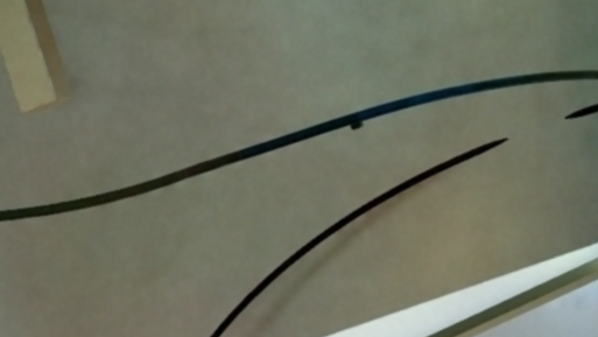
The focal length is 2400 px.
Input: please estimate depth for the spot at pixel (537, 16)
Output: 2.1m, roughly.
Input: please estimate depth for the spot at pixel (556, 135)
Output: 2.1m, roughly.
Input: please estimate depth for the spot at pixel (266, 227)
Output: 2.2m, roughly.
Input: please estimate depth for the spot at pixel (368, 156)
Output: 2.2m, roughly.
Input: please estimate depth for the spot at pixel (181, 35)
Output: 2.2m, roughly.
